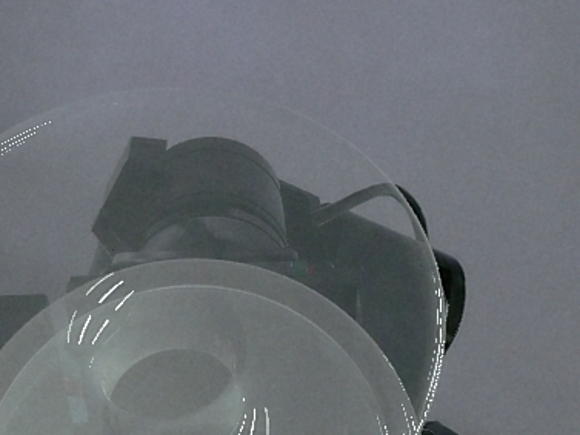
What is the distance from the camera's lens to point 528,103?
2.457 feet

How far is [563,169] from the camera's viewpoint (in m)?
0.780

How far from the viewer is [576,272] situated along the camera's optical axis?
2.758ft

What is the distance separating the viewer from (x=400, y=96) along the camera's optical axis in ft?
2.494

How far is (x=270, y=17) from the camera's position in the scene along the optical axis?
0.734m

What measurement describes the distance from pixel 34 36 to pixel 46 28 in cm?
1.6

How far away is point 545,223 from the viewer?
0.814 m

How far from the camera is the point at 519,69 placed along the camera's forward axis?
733 mm

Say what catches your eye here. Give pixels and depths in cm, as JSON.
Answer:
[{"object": "clear wine glass", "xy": [122, 309], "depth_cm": 8.3}]

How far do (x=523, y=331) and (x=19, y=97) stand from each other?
565mm

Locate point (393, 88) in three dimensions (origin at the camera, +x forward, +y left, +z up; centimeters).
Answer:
(75.7, -9.1, 11.5)

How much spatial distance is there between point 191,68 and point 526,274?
0.385 metres

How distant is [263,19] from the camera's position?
0.736 metres

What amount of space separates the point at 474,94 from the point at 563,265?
0.205 metres

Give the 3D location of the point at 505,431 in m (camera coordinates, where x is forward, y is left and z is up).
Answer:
(0.974, -0.243, -0.243)
